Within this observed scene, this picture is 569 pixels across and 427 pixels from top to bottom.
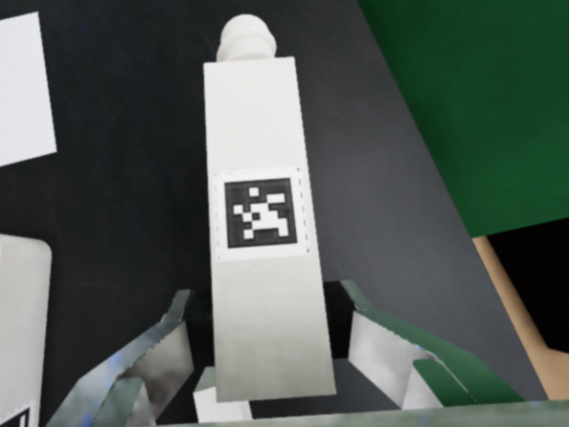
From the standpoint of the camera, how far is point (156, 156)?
0.152 m

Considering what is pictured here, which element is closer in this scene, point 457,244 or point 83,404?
point 83,404

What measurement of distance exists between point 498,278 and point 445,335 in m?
1.081

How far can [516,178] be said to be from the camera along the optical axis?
0.493 m

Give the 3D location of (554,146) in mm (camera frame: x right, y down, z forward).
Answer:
(405, -98, 443)

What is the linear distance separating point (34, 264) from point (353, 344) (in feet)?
0.567

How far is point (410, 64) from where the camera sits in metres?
0.508

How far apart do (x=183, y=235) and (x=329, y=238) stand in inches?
3.74

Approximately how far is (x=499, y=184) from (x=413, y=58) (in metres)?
0.286

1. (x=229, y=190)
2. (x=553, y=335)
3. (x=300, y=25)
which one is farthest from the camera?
(x=553, y=335)

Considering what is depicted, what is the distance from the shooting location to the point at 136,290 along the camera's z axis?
12.8 cm

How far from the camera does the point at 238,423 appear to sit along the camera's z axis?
0.097 ft

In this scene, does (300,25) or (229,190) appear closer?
(229,190)

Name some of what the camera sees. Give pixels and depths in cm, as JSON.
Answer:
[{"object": "white desk leg", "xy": [264, 322], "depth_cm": 5.9}]

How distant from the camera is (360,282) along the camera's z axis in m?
0.152

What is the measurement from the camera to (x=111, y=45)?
16.8 centimetres

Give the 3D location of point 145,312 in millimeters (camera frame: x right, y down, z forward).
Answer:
(-88, 62, 126)

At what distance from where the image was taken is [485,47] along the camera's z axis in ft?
1.445
